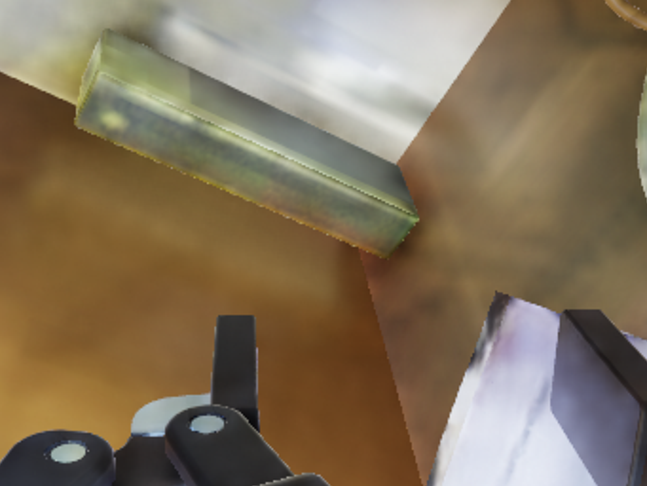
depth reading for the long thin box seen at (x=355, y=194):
325 mm
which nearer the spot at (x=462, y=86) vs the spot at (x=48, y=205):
the spot at (x=48, y=205)
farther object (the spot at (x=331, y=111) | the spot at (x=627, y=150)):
the spot at (x=331, y=111)
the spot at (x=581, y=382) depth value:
158 mm
